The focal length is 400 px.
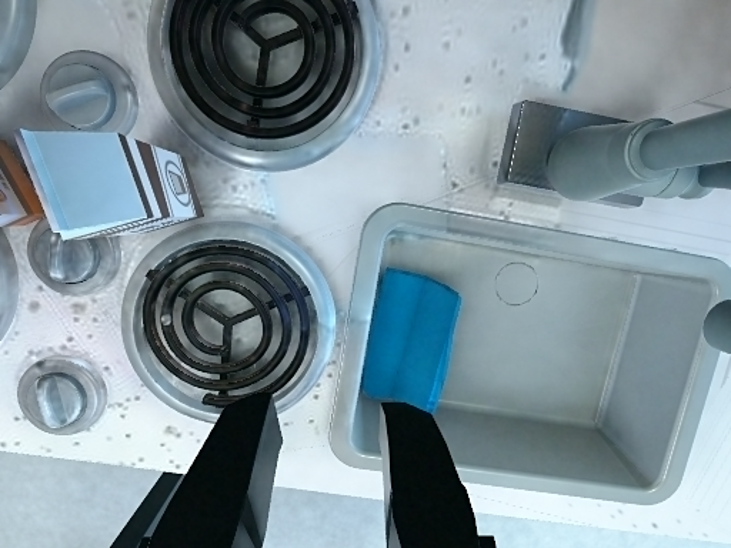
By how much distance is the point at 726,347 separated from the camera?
0.447 ft

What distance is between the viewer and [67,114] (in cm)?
22.9

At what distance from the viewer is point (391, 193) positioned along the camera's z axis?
25.5 cm

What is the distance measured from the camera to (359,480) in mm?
284

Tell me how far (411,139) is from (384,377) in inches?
7.46

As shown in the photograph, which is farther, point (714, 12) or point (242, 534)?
point (714, 12)

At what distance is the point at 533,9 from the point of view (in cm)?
24.3

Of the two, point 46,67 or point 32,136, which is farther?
point 46,67

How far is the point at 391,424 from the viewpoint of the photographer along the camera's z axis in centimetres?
10.7

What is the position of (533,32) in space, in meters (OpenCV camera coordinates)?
(0.103, -0.148, 0.245)

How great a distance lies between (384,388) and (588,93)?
25.7 cm

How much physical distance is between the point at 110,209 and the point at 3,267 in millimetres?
138

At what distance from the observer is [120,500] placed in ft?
3.037

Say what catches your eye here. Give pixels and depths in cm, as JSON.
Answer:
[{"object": "blue folded cloth", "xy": [404, 331], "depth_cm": 32.7}, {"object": "tap spout", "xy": [683, 146], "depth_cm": 16.0}, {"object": "stove knob", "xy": [74, 94], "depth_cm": 22.0}]

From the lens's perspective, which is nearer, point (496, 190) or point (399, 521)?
point (399, 521)

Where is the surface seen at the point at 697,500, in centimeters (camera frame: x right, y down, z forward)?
(24.8, 16.9, 29.9)

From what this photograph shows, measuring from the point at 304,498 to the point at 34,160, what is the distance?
38.81 inches

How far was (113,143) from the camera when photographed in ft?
0.562
